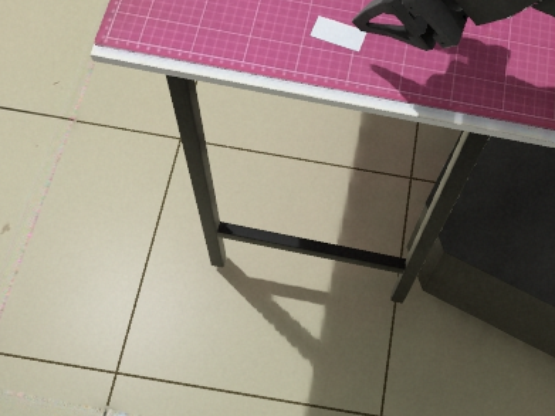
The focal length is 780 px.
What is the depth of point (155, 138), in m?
1.551
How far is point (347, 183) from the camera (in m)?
1.543
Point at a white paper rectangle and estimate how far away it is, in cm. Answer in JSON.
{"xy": [355, 36], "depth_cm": 76.3}
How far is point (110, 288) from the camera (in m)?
1.415
